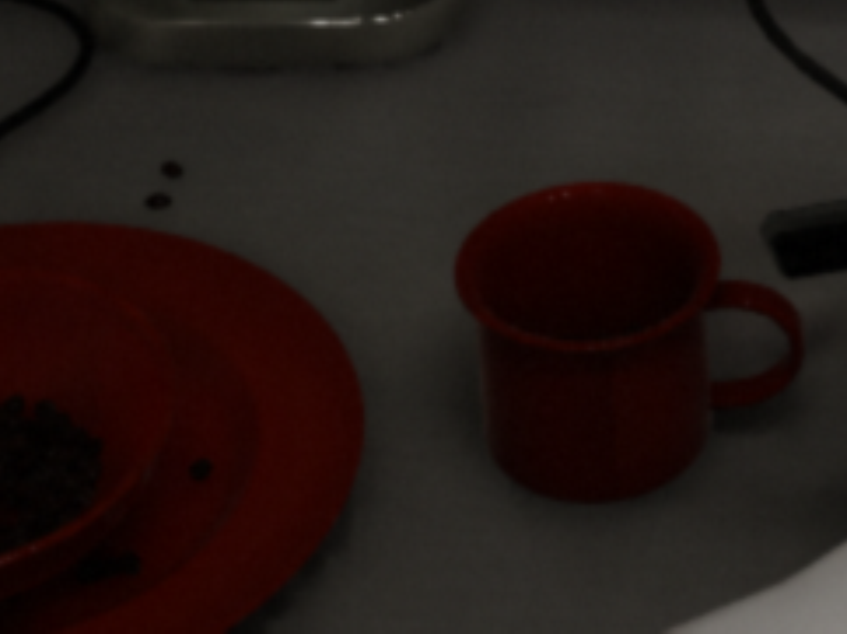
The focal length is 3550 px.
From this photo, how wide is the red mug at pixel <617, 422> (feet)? Around 0.3 ft across.
